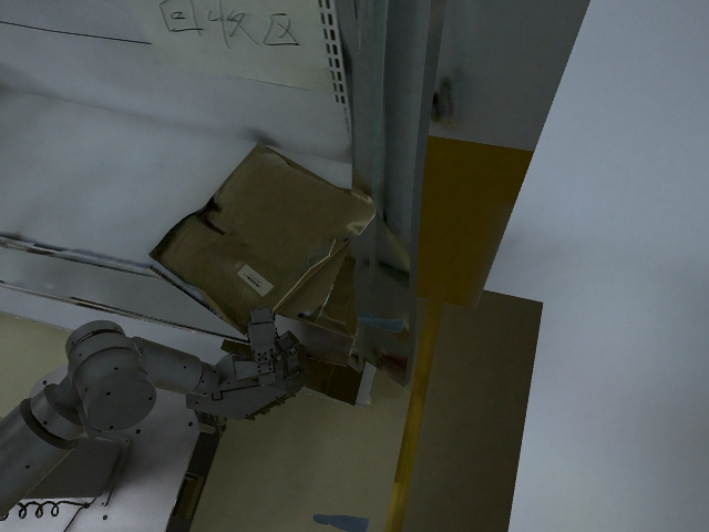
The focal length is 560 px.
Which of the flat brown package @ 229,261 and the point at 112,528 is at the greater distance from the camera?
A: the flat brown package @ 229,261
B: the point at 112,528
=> B: the point at 112,528
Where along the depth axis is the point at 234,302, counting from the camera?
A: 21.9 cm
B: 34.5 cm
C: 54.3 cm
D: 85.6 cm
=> D: 85.6 cm
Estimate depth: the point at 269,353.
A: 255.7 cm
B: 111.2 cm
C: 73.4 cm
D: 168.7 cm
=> C: 73.4 cm
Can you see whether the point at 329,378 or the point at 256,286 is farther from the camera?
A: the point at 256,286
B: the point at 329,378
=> B: the point at 329,378
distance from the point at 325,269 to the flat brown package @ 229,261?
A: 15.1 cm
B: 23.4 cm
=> A: 15.1 cm
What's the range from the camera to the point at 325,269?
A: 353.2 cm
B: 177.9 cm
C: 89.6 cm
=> C: 89.6 cm
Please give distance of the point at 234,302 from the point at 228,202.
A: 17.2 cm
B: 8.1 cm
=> A: 17.2 cm
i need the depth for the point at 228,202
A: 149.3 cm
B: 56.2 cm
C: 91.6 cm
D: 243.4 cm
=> C: 91.6 cm
